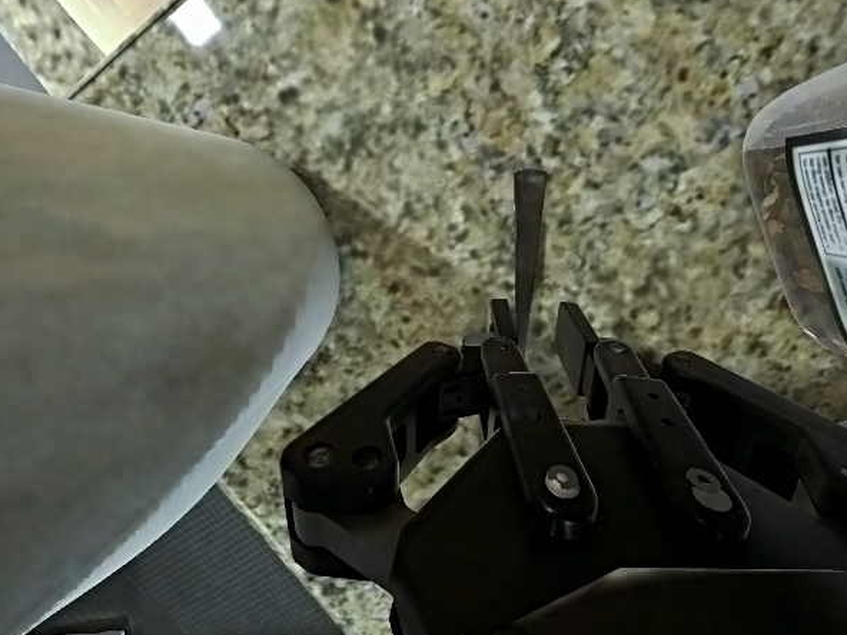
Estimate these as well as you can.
Question: Is the gripper lined up with the metal spoon to within 1.3 centimeters? (Y/N)
Answer: N.

Question: Sideways, where's the surface at (630, 72) compared to the fingertips? Roughly is fine.
Answer: Right by 5 centimeters.

Question: How far sideways, vertically and forward or back is the surface at (677, 179) from the tool tip? Roughly is fine.
Answer: Right by 7 centimeters, up by 6 centimeters, forward by 4 centimeters.

